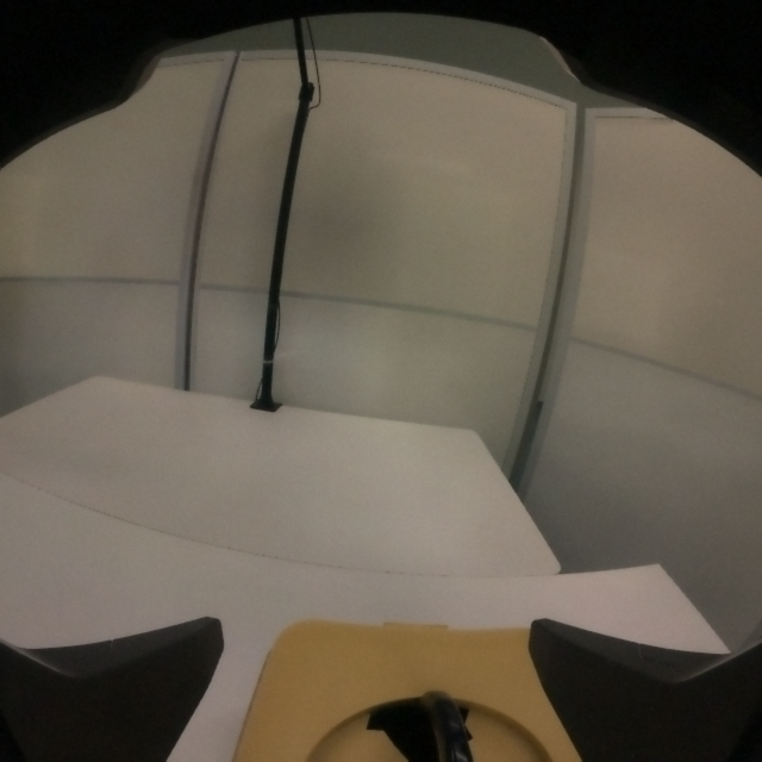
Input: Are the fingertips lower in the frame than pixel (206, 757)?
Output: Nope
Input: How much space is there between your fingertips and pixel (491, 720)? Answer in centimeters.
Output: 12.6 centimeters
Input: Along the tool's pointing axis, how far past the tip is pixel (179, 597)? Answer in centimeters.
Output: 28.7 centimeters
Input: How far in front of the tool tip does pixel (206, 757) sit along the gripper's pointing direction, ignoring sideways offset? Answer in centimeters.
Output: 12.6 centimeters
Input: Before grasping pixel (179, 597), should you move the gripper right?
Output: Nope
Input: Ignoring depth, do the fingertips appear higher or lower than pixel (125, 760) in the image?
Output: Higher
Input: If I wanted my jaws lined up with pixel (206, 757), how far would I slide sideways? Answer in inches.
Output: Left: 5.6 inches
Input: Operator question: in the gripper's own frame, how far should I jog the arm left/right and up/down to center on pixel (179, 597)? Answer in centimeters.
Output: Left: 23.2 centimeters, then down: 14.2 centimeters
